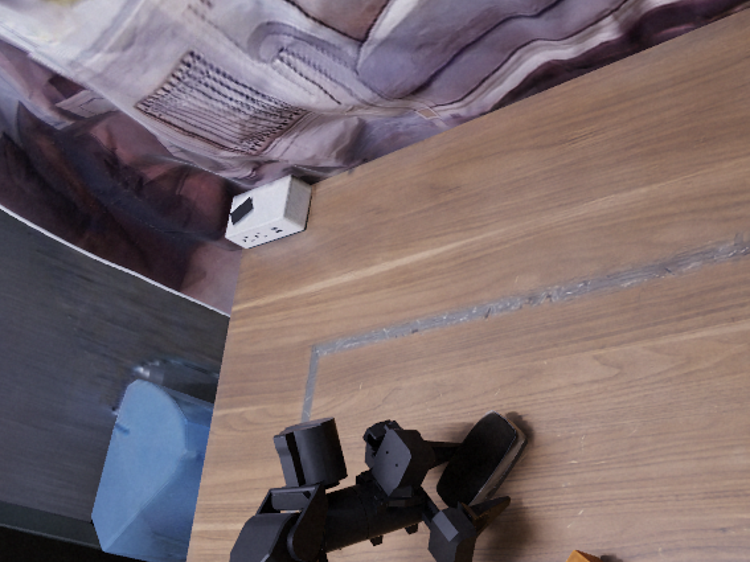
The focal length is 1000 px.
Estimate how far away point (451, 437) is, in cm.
113.8
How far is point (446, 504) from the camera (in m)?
1.077
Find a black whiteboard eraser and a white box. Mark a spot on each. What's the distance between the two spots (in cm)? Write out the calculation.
Black whiteboard eraser: pixel (500, 448), depth ≈ 104.4 cm
White box: pixel (258, 222), depth ≈ 147.9 cm
Offset across the image ≈ 42.4 cm
Depth offset = 147.9 − 104.4 = 43.5 cm
Straight-line distance = √(offset across the image² + depth offset²) = √(42.4² + 43.5²) = 60.7 cm
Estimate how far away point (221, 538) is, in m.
1.406
